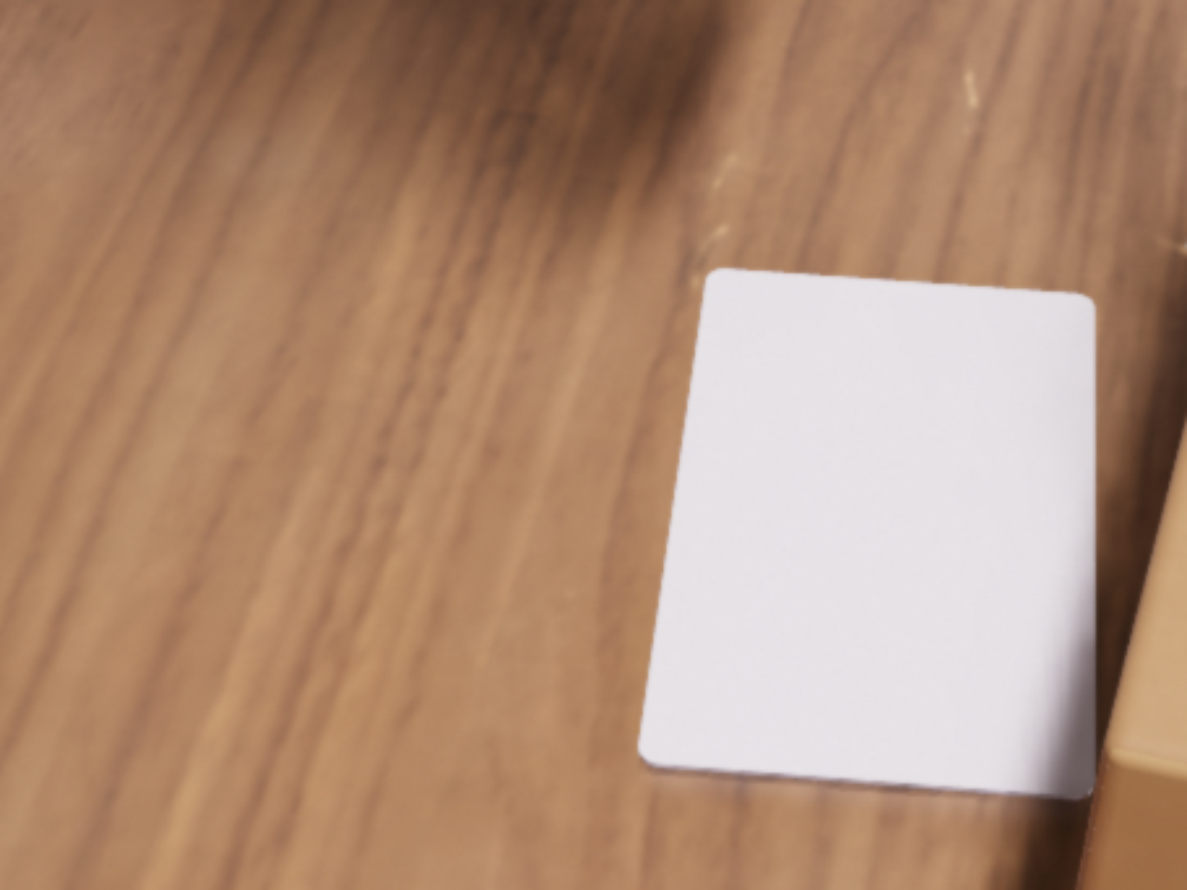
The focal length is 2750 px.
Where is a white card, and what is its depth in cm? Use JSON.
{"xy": [904, 607], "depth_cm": 34.2}
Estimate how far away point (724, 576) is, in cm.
34.5
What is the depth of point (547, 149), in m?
0.406
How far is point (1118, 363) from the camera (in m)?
0.377
